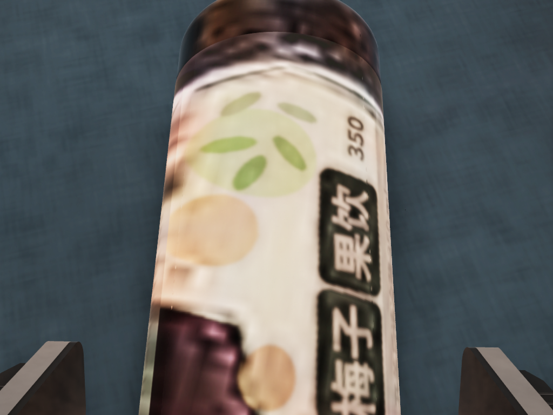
- Tell me the distance from the viewpoint to the point at (200,407). (in mm)
- Somewhere near 134 mm.
- Tell me by how much the point at (236,83) is farther from the camera than the point at (42,382). (in mm)
- 50 mm more distance.
- Tell me the distance between the camera and the point at (395,75). (in mm)
- It's 249 mm away.
- Can you see whether the point at (101,27) or the point at (38,247) is farther from the camera?
- My answer is the point at (101,27).
- Compute the depth of the point at (55,136) in camera coordinates. (in mm)
- 235 mm.
